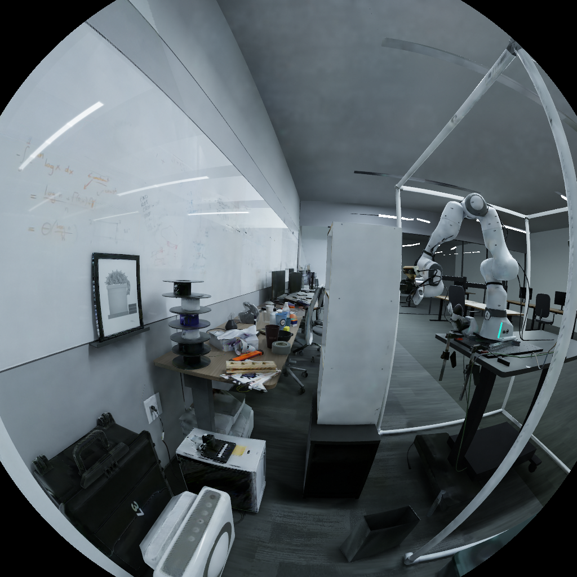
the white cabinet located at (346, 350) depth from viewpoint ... 0.919 m
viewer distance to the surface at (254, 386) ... 0.876 m
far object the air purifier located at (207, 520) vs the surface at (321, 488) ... the surface at (321, 488)
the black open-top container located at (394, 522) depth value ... 0.579 m
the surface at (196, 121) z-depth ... 1.135 m
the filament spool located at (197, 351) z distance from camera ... 1.012 m
